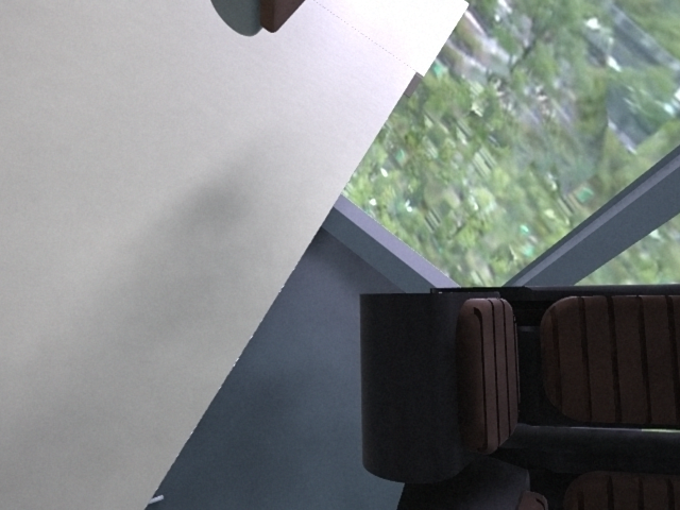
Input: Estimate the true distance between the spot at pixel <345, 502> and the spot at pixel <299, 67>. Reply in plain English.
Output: A string stretched from the spot at pixel <345, 502> to the spot at pixel <299, 67> would measure 91.2 cm.
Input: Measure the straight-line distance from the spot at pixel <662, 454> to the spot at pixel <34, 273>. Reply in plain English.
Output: A straight line from the spot at pixel <662, 454> to the spot at pixel <34, 273> would be 16.1 cm long.
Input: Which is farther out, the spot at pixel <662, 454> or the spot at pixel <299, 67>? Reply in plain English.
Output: Between the spot at pixel <299, 67> and the spot at pixel <662, 454>, the one that lies farther from the camera is the spot at pixel <299, 67>.
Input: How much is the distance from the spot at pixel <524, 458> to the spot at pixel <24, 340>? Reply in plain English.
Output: The distance of the spot at pixel <524, 458> from the spot at pixel <24, 340> is about 13.1 cm.
